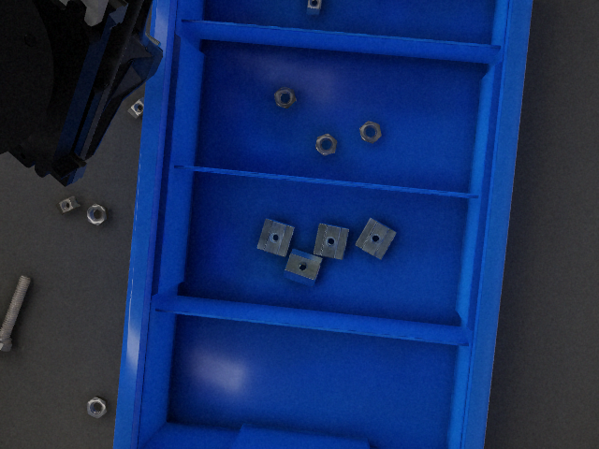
### How far is the small nut seen at (283, 244) to the hex nut seen at (282, 89)?
A) 6 inches
B) 4 inches
C) 3 inches
D) 8 inches
B

### How far does the camera sit from the silver ring shaped nut seen at (319, 144)?
A) 22 inches
B) 32 inches
A

### what is distance of the hex nut seen at (282, 89) to the camera
A) 22 inches
B) 11 inches
C) 43 inches
A

### distance camera the silver screw seen at (7, 344)
A) 15 inches
B) 23 inches
C) 10 inches
D) 35 inches
B

### What is the depth value of the small nut seen at (283, 244)?
A) 2 inches
B) 22 inches
C) 5 inches
D) 10 inches
B

### Depth reading at point (561, 65)?
A) 43 inches
B) 11 inches
C) 22 inches
D) 86 inches
C

